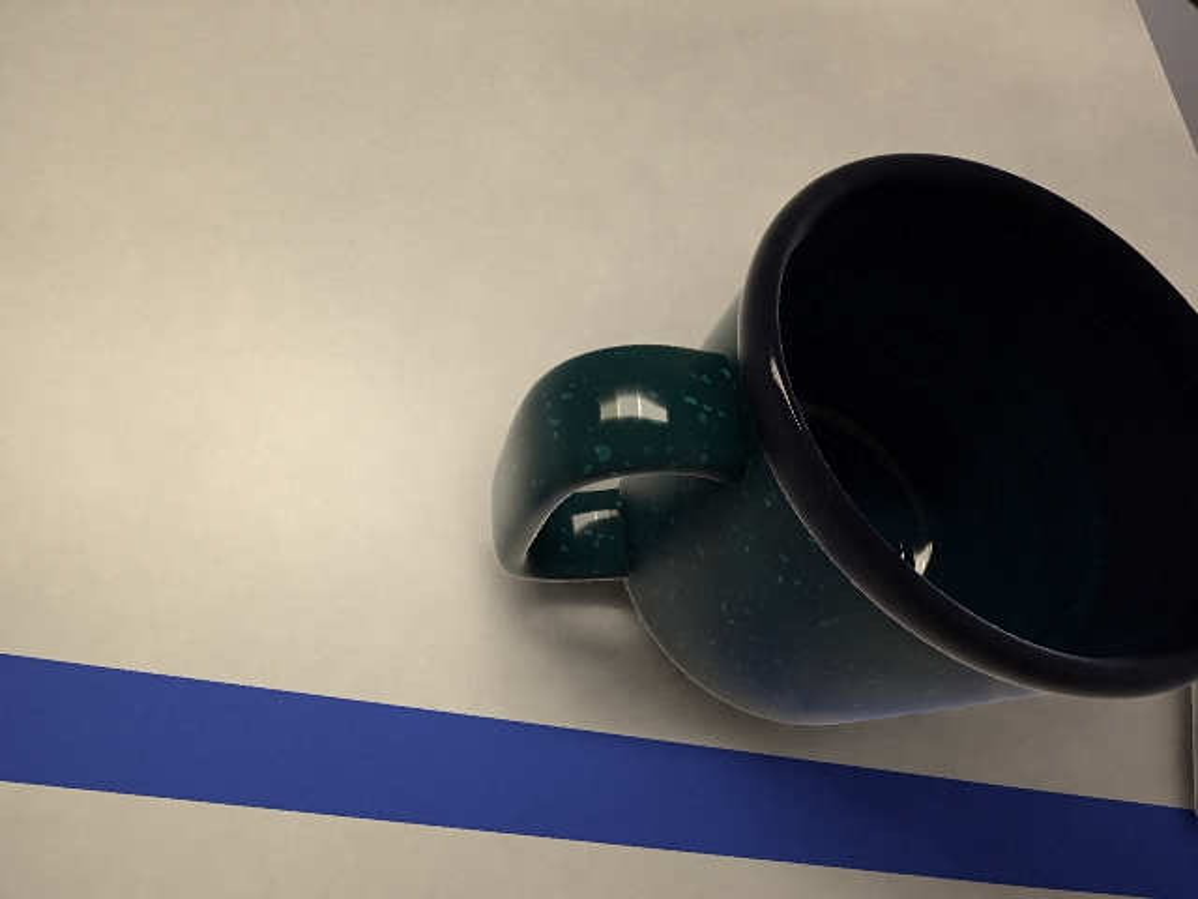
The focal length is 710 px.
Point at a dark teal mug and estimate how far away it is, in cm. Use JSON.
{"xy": [891, 515], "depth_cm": 20.1}
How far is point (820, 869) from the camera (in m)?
0.17
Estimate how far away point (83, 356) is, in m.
0.17
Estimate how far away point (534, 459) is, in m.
0.12
